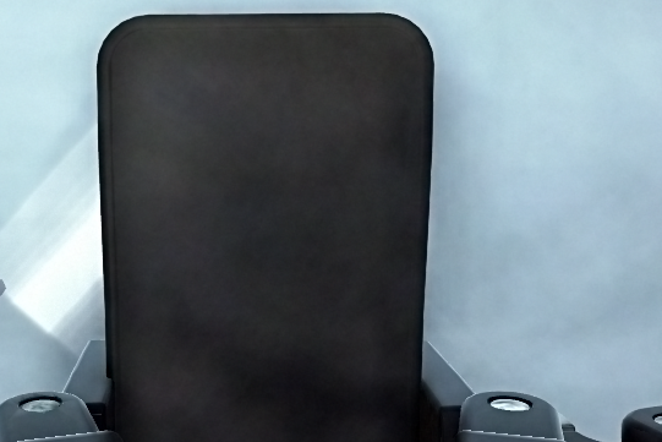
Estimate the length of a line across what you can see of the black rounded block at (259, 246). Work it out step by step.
Real span ≈ 4.9 cm
Endpoints: (101, 246), (428, 246)
Span in the image = 428 - 101 = 327 px
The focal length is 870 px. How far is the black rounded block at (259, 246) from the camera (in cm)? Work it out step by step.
Depth = focal length · real span / span in the image = 870 · 4.9 / 327 = 13.0 cm
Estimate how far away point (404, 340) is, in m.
0.131
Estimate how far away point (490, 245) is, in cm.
16.3
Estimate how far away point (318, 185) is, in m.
0.131
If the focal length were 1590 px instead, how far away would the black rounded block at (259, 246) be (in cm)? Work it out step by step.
Depth = focal length · real span / span in the image = 1590 · 4.9 / 327 = 23.8 cm
